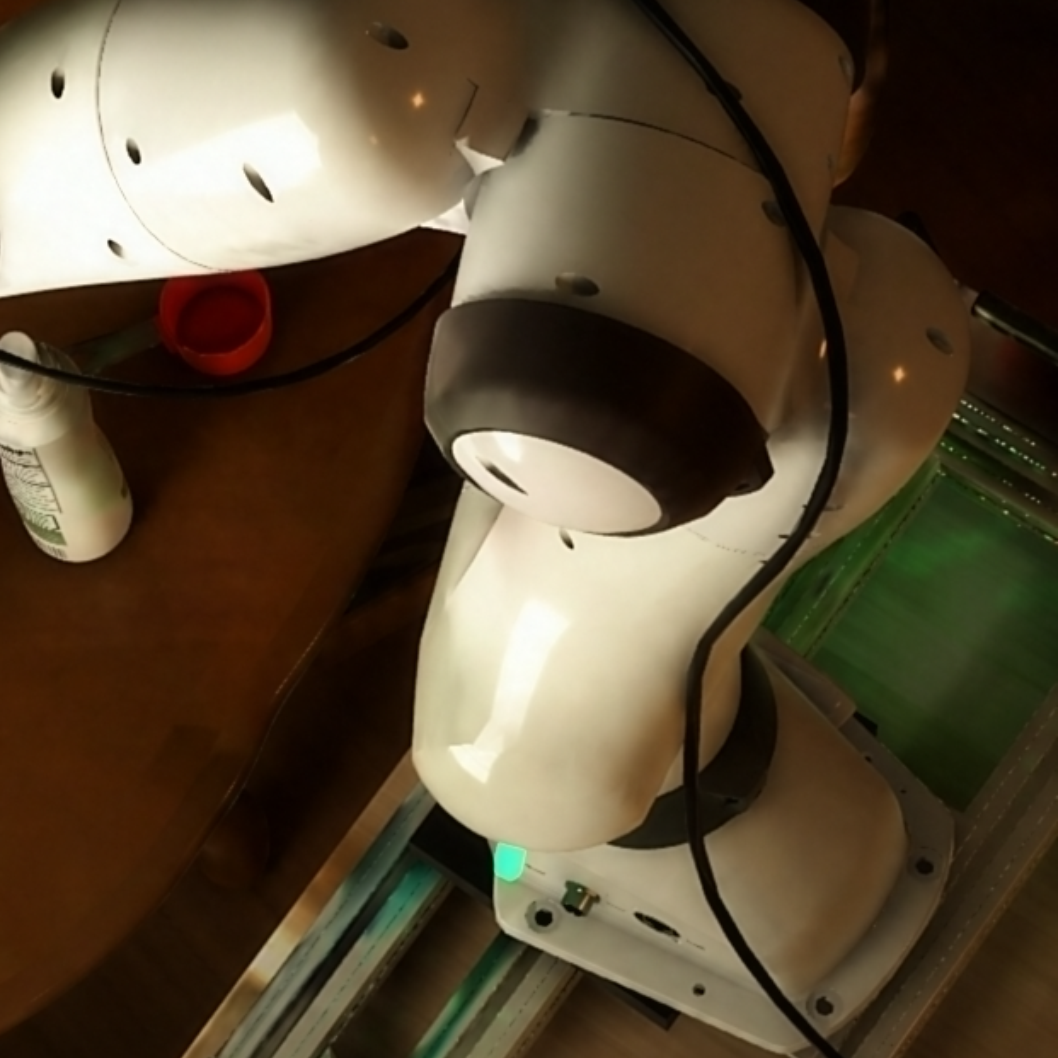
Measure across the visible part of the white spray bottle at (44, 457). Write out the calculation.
Physical size ~ 5.0 cm
Endpoints: (5, 475), (102, 432)
Size in pixels = sqrt((102 - 5)**2 + (475 - 432)**2) = 106 px
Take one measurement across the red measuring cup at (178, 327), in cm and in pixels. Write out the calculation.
Physical size ~ 8.6 cm
Endpoints: (97, 336), (270, 318)
Size in pixels = sqrt((270 - 97)**2 + (336 - 318)**2) = 174 px
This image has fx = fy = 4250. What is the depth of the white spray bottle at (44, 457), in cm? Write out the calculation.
Depth = focal length * physical size / size in pixels = 4250 * 5.0 / 106 = 200.5 cm
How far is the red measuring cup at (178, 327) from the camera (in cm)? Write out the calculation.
Depth = focal length * physical size / size in pixels = 4250 * 8.6 / 174 = 210.1 cm
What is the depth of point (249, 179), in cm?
134.8
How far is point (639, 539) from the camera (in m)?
1.505
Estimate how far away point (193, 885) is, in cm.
281.1
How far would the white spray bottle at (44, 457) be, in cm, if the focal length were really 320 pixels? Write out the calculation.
Depth = focal length * physical size / size in pixels = 320 * 5.0 / 106 = 15.1 cm
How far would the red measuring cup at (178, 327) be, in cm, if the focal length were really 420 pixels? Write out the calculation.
Depth = focal length * physical size / size in pixels = 420 * 8.6 / 174 = 20.8 cm
